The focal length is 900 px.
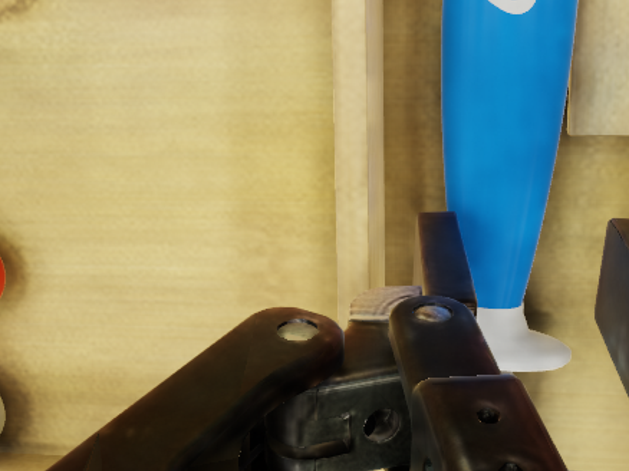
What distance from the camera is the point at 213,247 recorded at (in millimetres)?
193

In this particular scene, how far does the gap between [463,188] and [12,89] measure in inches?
3.83

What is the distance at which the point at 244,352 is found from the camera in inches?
4.42

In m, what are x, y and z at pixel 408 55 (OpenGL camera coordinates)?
(0.019, 0.036, -0.176)

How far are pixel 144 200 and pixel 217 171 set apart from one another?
0.018 metres

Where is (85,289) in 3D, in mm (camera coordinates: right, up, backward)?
(-51, -12, -201)

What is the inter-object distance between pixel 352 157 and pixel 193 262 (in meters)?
0.058

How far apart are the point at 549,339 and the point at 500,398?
0.284ft

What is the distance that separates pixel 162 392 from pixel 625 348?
3.23 inches

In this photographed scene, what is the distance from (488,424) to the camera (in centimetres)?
9.2

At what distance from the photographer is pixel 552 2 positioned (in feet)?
0.513

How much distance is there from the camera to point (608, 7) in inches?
6.51

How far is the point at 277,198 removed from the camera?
0.188 metres

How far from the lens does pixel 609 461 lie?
0.629ft

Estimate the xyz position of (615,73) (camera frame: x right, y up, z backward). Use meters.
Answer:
(0.057, 0.031, -0.168)

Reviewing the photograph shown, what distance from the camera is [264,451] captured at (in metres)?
0.131

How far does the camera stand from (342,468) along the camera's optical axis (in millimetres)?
123

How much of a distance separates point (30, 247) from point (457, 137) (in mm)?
98
